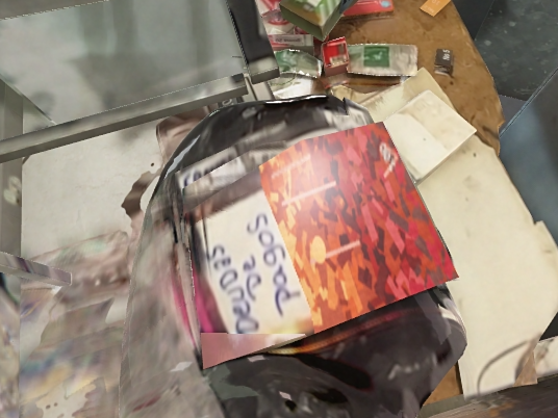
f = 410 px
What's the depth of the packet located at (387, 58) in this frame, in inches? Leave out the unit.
21.9
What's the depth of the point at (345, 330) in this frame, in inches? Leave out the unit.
14.9
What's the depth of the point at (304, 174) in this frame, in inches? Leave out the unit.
15.2
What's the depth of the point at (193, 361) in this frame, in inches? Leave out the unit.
14.4
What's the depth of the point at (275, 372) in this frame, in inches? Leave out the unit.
13.6
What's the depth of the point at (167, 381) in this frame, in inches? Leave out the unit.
14.3
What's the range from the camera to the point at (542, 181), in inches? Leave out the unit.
31.5
